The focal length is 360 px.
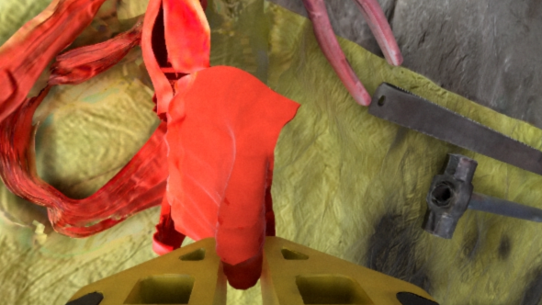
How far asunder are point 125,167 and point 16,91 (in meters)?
0.07

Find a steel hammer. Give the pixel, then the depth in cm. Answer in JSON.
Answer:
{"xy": [457, 181], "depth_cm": 40.8}

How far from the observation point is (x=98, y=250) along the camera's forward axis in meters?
0.20

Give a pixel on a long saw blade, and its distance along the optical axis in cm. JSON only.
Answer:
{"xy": [396, 109], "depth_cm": 33.9}

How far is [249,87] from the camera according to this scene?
0.10 m

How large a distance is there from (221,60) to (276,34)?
1.70 inches

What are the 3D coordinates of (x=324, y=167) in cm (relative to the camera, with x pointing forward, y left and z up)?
(30.4, -3.5, -0.9)

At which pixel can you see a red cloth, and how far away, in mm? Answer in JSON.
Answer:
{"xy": [236, 145], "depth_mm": 85}

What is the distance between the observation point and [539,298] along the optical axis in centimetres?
73.6

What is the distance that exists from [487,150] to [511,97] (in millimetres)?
101

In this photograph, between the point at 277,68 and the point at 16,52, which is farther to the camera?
the point at 277,68

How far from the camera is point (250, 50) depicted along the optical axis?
0.720 ft

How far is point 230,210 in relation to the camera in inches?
3.04

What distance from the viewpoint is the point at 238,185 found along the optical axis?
3.14 inches

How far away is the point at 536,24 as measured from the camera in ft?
1.58

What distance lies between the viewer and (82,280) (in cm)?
19.5

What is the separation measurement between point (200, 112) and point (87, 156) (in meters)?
0.10

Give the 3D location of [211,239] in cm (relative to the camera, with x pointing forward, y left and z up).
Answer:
(8.7, 1.7, -2.0)
